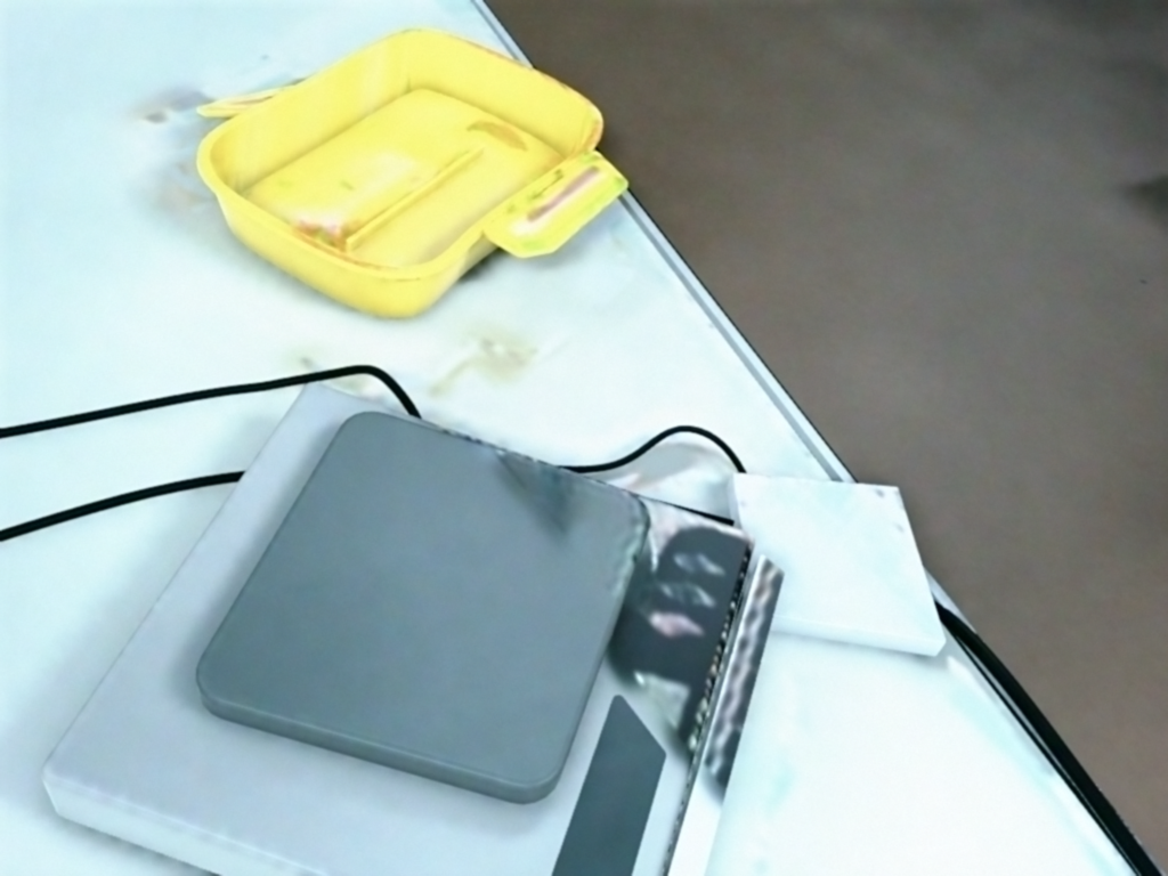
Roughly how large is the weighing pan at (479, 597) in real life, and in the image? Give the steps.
Real span ≈ 11.3 cm
Edges: (263, 553), (602, 663)
Apparent span = √((602 - 263)² + (663 - 553)²) = 356 px
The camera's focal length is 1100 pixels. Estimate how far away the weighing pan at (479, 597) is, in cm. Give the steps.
Distance from the camera = focal length × real span / apparent span = 1100 × 11.3 / 356 = 34.9 cm
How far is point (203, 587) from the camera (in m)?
0.354
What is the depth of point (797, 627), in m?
0.411
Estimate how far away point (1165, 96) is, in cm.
78.6
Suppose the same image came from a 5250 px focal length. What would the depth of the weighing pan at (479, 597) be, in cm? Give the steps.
Distance from the camera = focal length × real span / apparent span = 5250 × 11.3 / 356 = 166.6 cm
